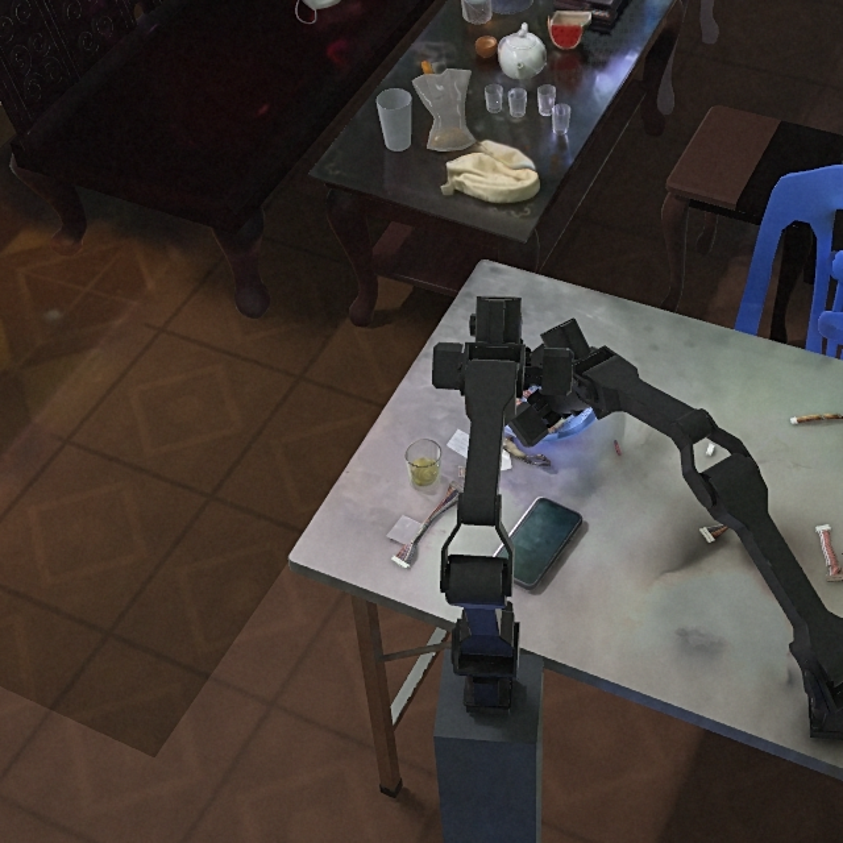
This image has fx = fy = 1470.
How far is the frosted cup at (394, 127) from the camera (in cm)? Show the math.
Actual size: about 13.8 cm
Opposite edges: (394, 88), (394, 151)
Apparent size = 151 - 88 = 63 px
Distance from the camera = focal length * actual size / apparent size = 1470 * 13.8 / 63 = 322.0 cm
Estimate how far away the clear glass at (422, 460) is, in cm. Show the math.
Actual size: about 8.1 cm
Opposite edges: (422, 438), (422, 491)
Apparent size = 491 - 438 = 53 px
Distance from the camera = focal length * actual size / apparent size = 1470 * 8.1 / 53 = 224.7 cm
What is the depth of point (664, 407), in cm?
196.4
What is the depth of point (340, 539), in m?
2.22
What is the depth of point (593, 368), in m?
2.08
